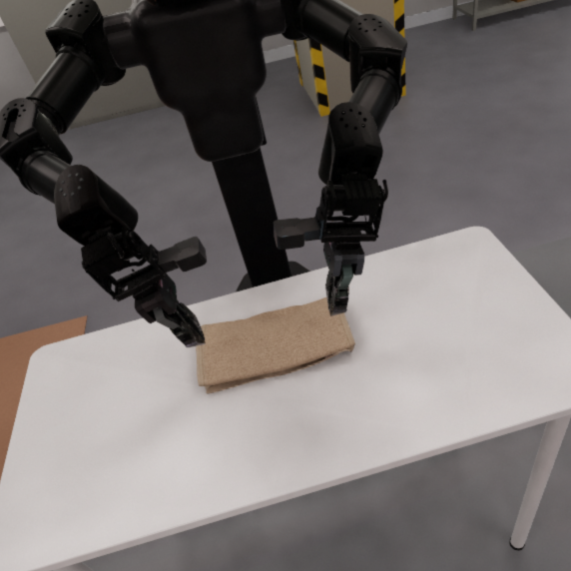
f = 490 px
<question>Taking depth into account, what's the distance between the brown towel near [271, 353] and the spot at [378, 398] (inches)? Reply in plain English.</question>
<answer>Roughly 9.9 in in a straight line.</answer>
<question>The brown towel near [271, 353] — depth (inches)? Reply in plain English.</question>
<answer>Looks like 41.2 in.</answer>
<question>I want to know how far the spot at [425, 461] is from the camera. Answer in inches. Reply in plain English.</question>
<answer>Approximately 63.9 in.</answer>
<question>From where this photo was taken, how far away is the spot at [170, 84] (inches)? Reply in plain English.</question>
<answer>Estimated at 47.4 in.</answer>
<question>Range to the spot at [48, 555] (inches)? Reply in plain English.</question>
<answer>Depth: 32.2 in.</answer>
<question>70 in — is the spot at [343, 443] closer than that to the camera?</question>
<answer>Yes</answer>
<question>From this vantage point, how far off is the spot at [378, 398] (inches)? Reply in plain English.</question>
<answer>Its depth is about 36.6 in.</answer>
<question>How much distance lies between the spot at [170, 84] and the spot at [254, 456], point to point (inches)? Reply in plain English.</question>
<answer>It's about 33.0 in.</answer>
